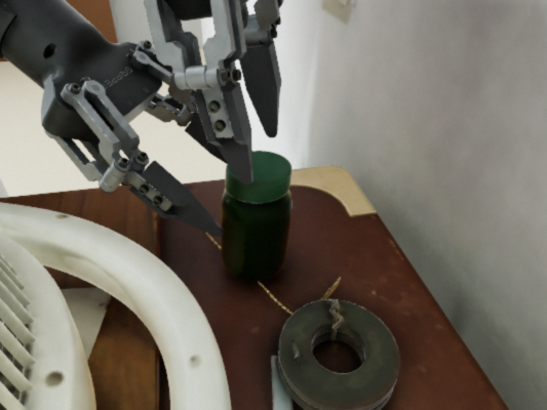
1. Checking: how far is the long flat white strip at x=284, y=399 from pixel x=3, y=342?
14.6 cm
2. Checking: how far is pixel x=11, y=328 from the dark stacked rings at x=344, y=391?
15.7 cm
3. Checking: how far is pixel x=242, y=315 from pixel x=281, y=165?
10.2 cm
4. Checking: how far is pixel x=266, y=368 from pixel x=110, y=321?
10.0 cm
